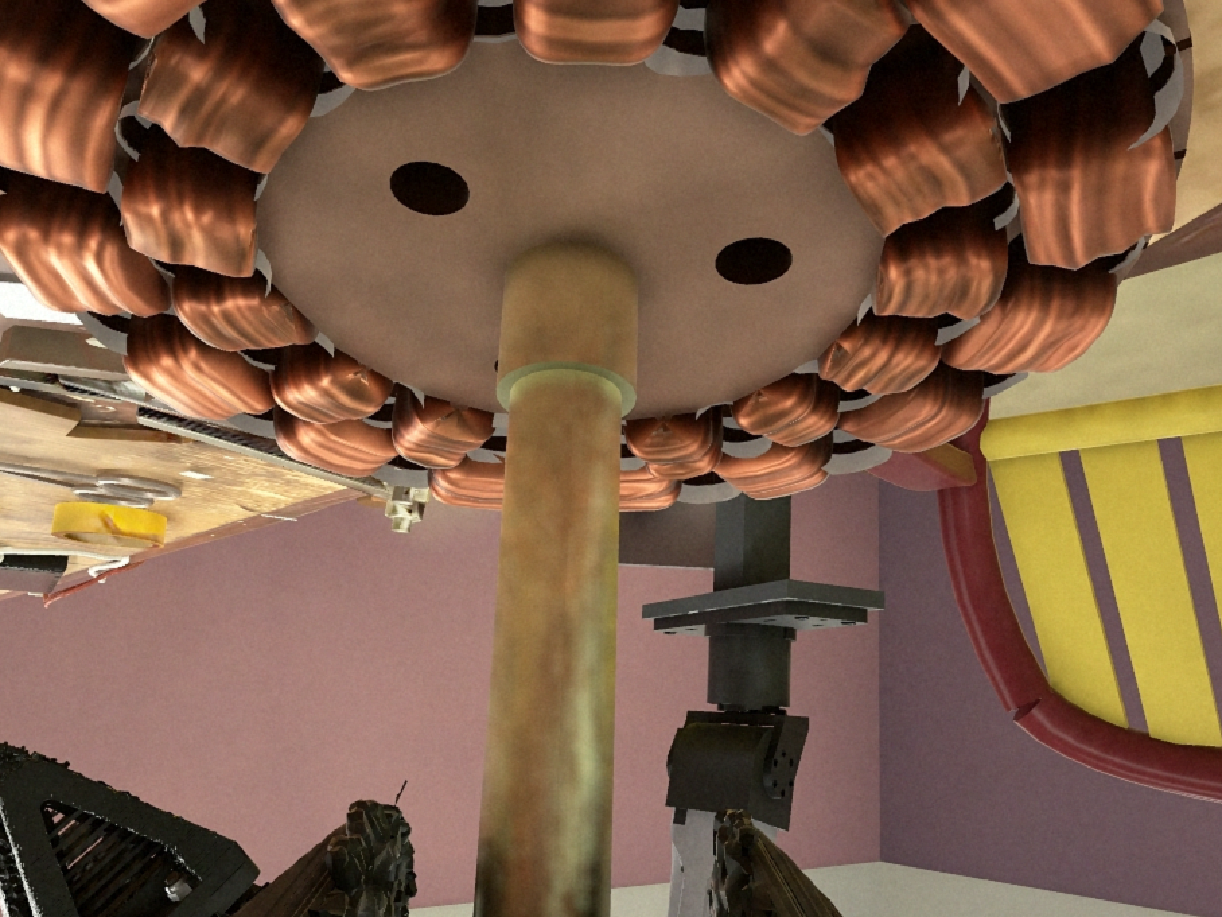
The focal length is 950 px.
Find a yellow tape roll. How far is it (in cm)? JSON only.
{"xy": [102, 524], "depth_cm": 41.0}
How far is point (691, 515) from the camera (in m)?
1.134
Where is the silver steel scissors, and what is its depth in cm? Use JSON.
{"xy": [131, 494], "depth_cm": 36.8}
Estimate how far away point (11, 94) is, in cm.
8.5
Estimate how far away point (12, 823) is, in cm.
31.2
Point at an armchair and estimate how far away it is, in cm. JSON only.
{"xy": [1061, 593], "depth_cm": 72.9}
